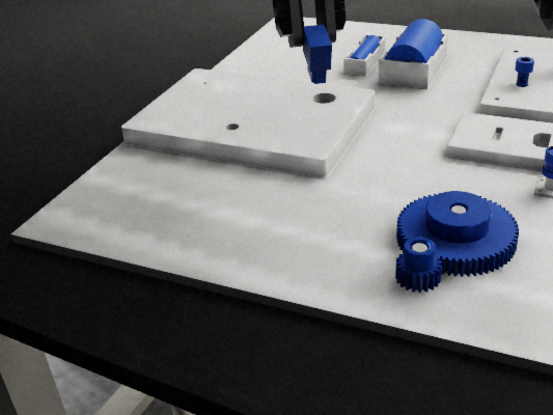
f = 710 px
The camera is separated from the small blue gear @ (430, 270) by 34.2 cm.
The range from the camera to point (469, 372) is 30.9 cm.
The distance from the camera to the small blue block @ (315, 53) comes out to 38.2 cm.
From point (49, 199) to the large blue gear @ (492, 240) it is 27.2 cm.
